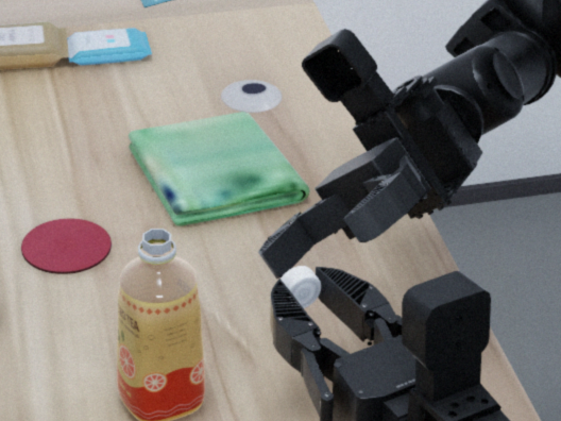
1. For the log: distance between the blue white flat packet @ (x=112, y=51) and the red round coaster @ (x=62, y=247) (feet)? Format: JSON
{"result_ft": 1.2}
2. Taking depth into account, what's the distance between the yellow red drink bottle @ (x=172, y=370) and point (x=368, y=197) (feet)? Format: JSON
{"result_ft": 0.8}
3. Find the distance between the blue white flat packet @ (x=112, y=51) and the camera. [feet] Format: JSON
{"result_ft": 6.3}
